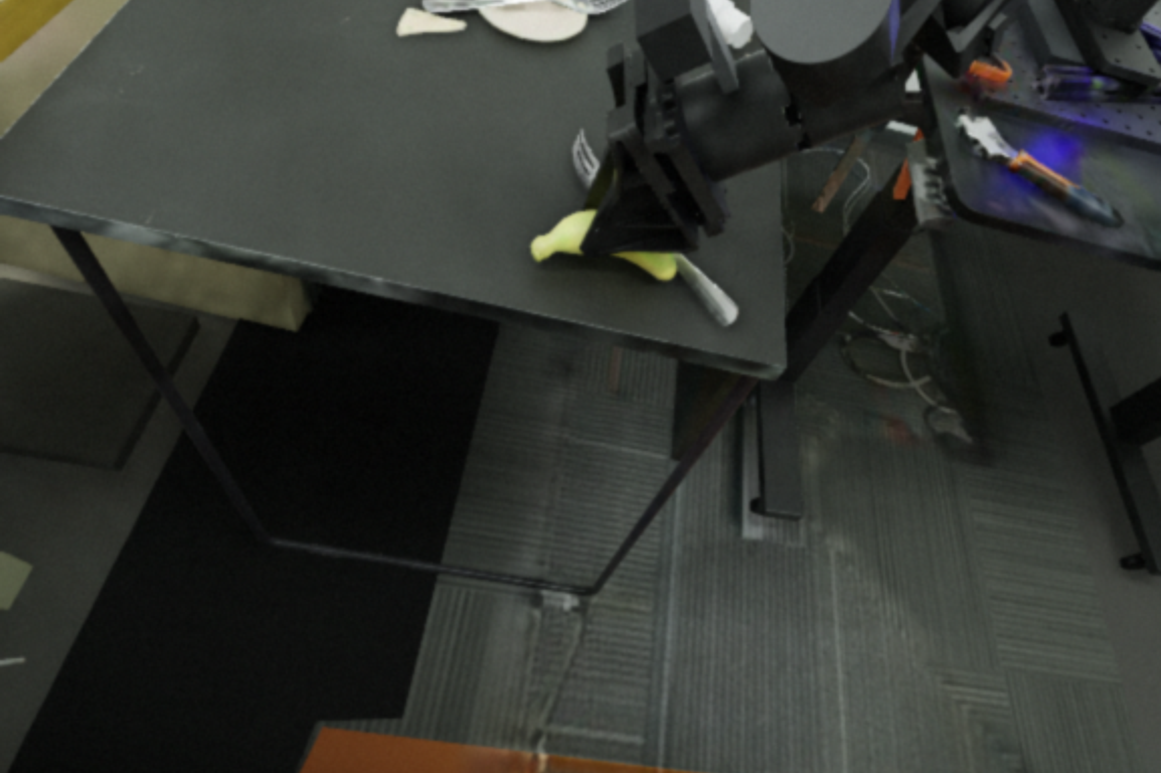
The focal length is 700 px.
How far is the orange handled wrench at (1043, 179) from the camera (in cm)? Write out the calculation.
True size ≈ 16.5 cm
Endpoints: (957, 119), (1115, 229)
Size in pixels = √((1115 - 957)² + (229 - 119)²) = 193 px
Depth = focal length × true size / size in pixels = 700 × 16.5 / 193 = 59.8 cm
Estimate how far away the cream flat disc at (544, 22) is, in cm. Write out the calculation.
True size ≈ 8.2 cm
Endpoints: (490, 22), (585, 22)
Size in pixels = 585 - 490 = 95 px
Depth = focal length × true size / size in pixels = 700 × 8.2 / 95 = 60.4 cm
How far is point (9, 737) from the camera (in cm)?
83.0
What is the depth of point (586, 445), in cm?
121.4
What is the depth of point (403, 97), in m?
0.514
